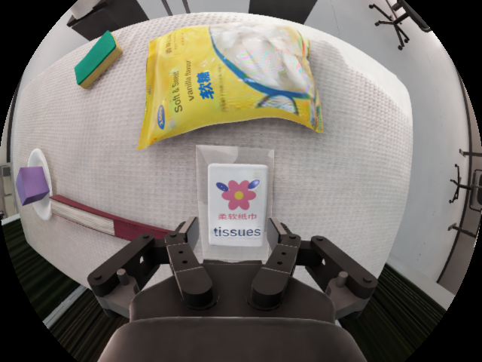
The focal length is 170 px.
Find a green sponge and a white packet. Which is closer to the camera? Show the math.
Green sponge: pixel (103, 54), depth ≈ 14.8 cm
White packet: pixel (234, 204), depth ≈ 19.4 cm
Depths: 14.8 < 19.4
Closer to the camera: green sponge
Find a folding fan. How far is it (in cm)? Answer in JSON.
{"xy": [101, 219], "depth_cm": 19.7}
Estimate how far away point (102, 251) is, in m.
0.223
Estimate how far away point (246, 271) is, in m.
0.072
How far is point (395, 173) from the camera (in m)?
0.221
